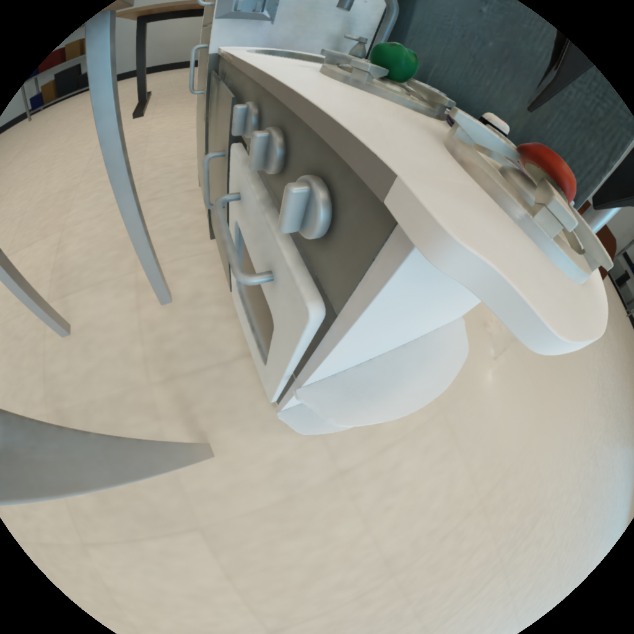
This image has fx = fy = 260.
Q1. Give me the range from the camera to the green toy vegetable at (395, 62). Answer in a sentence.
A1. Relative to the camera, the green toy vegetable at (395, 62) sits at a depth of 13.7 cm.

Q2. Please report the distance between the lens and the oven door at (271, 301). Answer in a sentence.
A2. The oven door at (271, 301) sits 23.1 cm from the camera.

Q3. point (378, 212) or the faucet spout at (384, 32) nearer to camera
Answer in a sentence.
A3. Checking point (378, 212) against the faucet spout at (384, 32), the one with less depth is point (378, 212).

